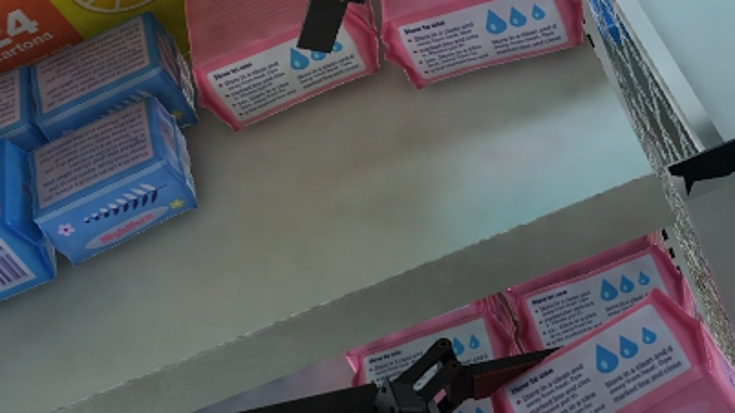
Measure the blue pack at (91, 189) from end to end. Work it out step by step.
Real span ≈ 13.5 cm
Edge pixels: (33, 218), (186, 144)
Apparent span = sqrt((186 - 33)^2 + (218 - 144)^2) = 170 px
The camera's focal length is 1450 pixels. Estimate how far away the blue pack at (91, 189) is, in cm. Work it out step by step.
Distance = focal length * real span / apparent span = 1450 * 13.5 / 170 = 115.1 cm
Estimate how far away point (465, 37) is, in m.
1.064
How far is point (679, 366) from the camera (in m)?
0.877
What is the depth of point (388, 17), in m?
1.061
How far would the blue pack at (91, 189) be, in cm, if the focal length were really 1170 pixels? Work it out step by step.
Distance = focal length * real span / apparent span = 1170 * 13.5 / 170 = 92.9 cm
